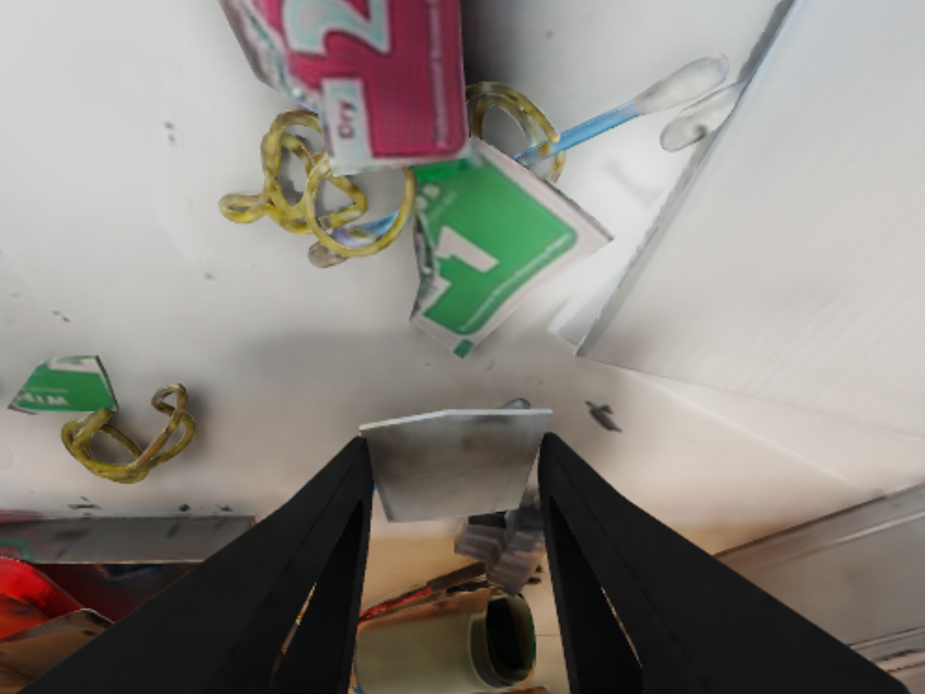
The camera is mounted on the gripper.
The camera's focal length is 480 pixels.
Operator: With a tolerance of 3 cm, is the gripper pointed at the green wipe packet near (494, 229)?
Robot: no
Operator: What is the separation between the fingertips and the yellow rubber bands near (144, 464) (centimeters)?
Robot: 8.7 cm
Operator: how far do the fingers have to go forward to get to the green wipe packet near (494, 229)
(Unit: centimeters)
Robot: 0.7 cm
